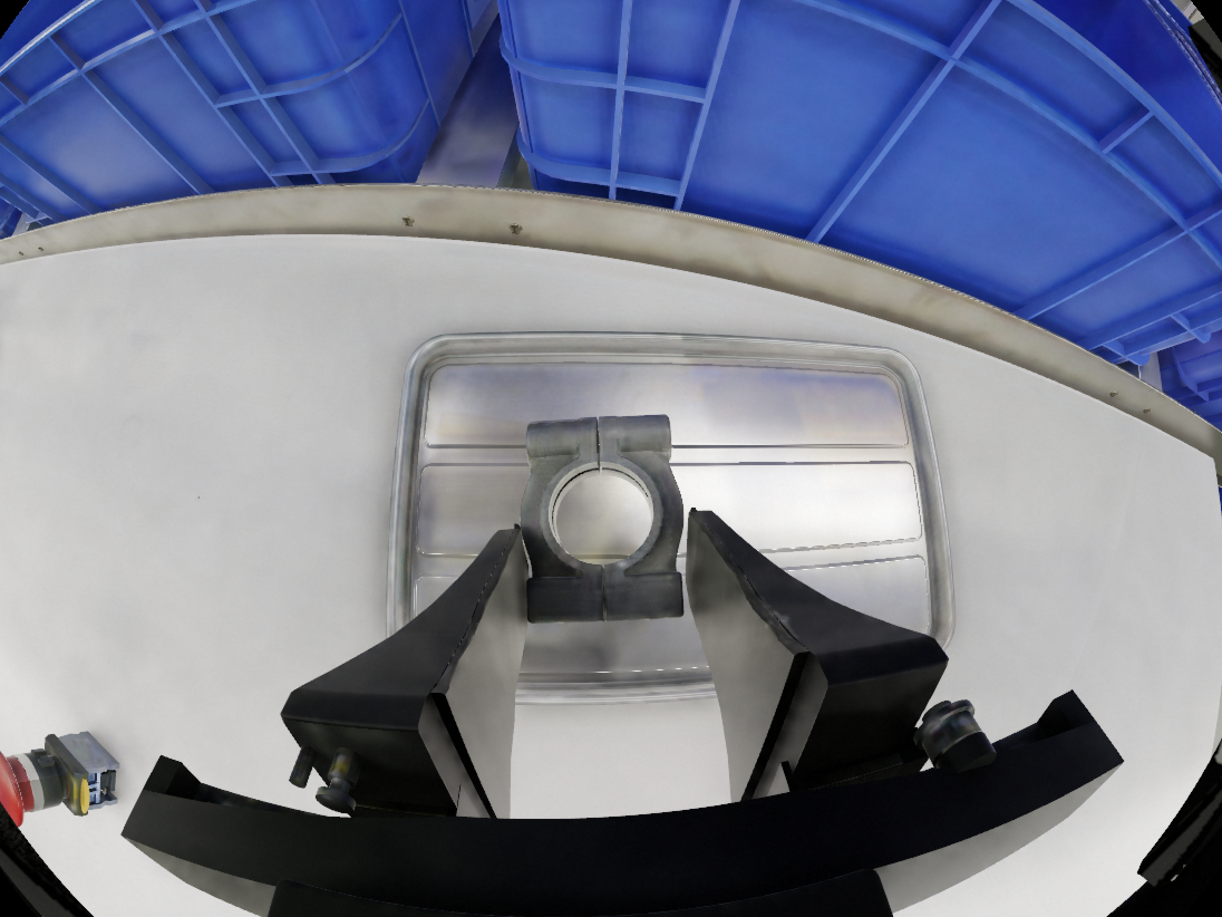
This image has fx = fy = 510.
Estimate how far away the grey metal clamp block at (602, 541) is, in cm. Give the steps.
Real span ≈ 5.1 cm
Opposite edges: (598, 427), (606, 621)
Span in pixels = √((606 − 598)² + (621 − 427)²) = 194 px
Distance from the camera = focal length × real span / span in pixels = 510 × 5.1 / 194 = 13.4 cm
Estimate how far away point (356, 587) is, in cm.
18.2
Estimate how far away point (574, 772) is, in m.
0.17
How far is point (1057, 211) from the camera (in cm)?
13.1
